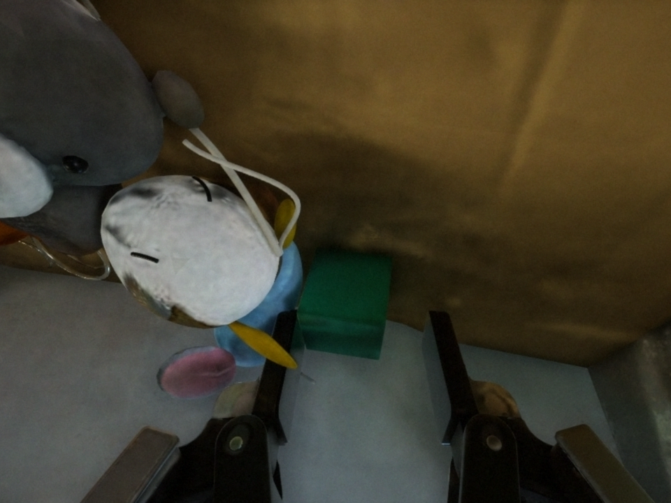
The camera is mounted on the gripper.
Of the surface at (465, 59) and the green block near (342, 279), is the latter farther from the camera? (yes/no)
Yes

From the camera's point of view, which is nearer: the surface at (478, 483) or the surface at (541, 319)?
The surface at (478, 483)

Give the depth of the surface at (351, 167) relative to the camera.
8.5 centimeters

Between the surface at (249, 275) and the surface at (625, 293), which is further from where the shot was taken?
The surface at (625, 293)

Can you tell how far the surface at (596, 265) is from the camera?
8.8 centimeters

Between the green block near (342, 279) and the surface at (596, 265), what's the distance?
7.9 centimeters

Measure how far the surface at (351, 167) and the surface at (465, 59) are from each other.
3.6 centimeters

